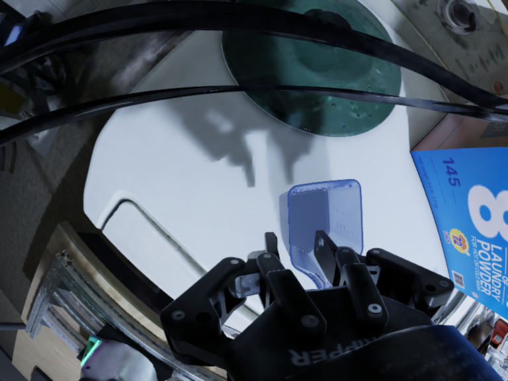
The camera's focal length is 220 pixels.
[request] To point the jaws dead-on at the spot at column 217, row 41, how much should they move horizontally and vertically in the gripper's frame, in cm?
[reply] Move the gripper 7.2 cm to the left and 20.0 cm up.
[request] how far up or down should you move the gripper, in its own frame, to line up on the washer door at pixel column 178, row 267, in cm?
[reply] Move 6.8 cm down.
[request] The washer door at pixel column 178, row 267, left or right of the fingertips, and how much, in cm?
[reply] 12.2 cm to the left, approximately.
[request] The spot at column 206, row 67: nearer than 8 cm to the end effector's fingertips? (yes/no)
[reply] No
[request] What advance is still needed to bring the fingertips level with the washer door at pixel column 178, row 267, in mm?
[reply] 67 mm more.
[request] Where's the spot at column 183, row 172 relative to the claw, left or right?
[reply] The spot at column 183, row 172? left.
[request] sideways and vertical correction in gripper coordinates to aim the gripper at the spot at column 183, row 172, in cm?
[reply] The alignment correction needed for the spot at column 183, row 172 in the end effector's frame is 10.3 cm to the left and 4.7 cm up.
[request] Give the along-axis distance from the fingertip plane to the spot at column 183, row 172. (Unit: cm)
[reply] Still 6.4 cm.
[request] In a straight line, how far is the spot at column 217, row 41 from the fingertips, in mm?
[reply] Roughly 229 mm.
